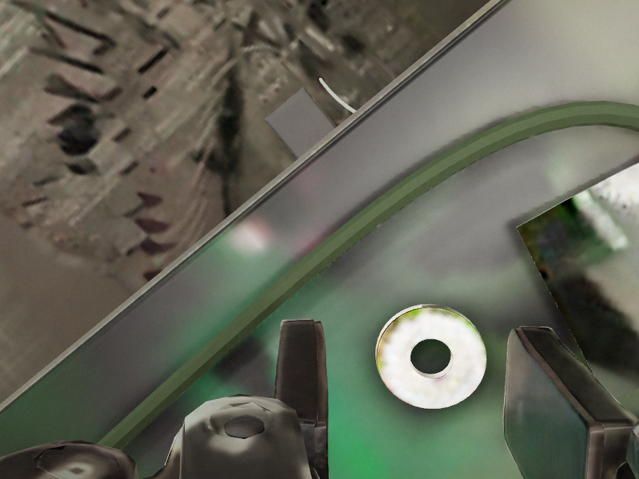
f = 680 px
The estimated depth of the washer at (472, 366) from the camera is 5in.
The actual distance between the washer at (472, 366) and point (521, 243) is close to 1in.
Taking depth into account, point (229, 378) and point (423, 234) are 2in apart.
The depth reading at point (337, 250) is 5in.
